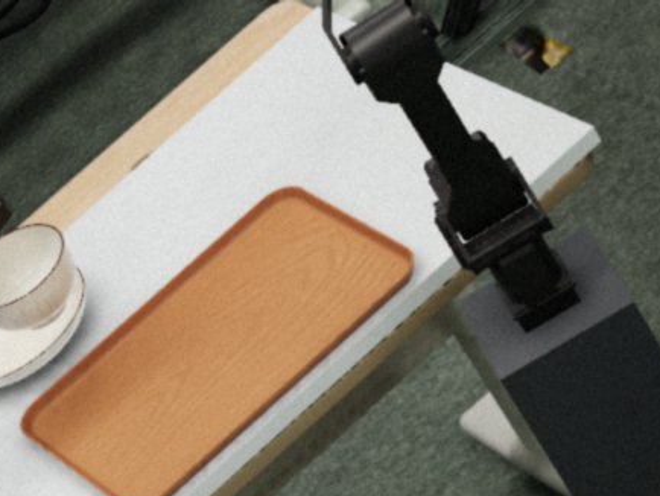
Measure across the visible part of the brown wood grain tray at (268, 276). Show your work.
Physical span ≈ 37.5 cm
Opposite edges: (76, 473), (358, 219)
Span in the image = √((358 - 76)² + (473 - 219)²) = 380 px
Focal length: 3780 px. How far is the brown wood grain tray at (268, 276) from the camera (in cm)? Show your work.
Distance from the camera = focal length × physical span / span in the image = 3780 × 37.5 / 380 = 373.0 cm
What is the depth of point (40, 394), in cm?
378.1
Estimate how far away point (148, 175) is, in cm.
396.1
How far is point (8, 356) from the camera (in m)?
3.841
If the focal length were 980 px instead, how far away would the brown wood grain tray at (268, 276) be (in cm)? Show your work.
Distance from the camera = focal length × physical span / span in the image = 980 × 37.5 / 380 = 96.7 cm
